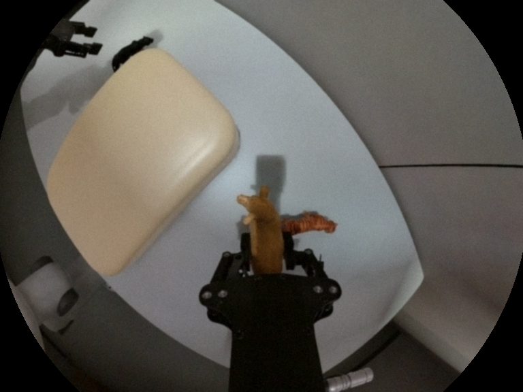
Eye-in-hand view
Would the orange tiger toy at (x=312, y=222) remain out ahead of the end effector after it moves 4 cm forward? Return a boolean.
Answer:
true
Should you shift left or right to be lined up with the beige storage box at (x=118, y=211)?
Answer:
left
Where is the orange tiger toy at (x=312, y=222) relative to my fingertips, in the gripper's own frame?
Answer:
right: 73 mm, down: 41 mm, forward: 89 mm
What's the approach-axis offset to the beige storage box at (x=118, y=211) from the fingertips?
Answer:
37 mm
